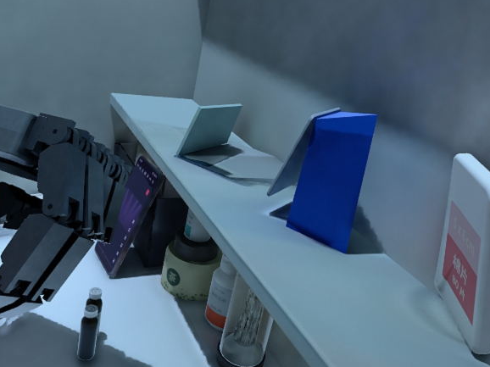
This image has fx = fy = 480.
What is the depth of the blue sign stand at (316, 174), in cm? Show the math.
Physical size ≈ 12.2 cm
Endpoints: (303, 234), (332, 109)
Apparent size = sqrt((332 - 303)^2 + (234 - 109)^2) = 128 px
Depth = focal length * physical size / apparent size = 480 * 12.2 / 128 = 45.8 cm
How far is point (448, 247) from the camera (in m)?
0.378
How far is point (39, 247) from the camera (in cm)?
32.3
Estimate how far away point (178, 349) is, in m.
0.563
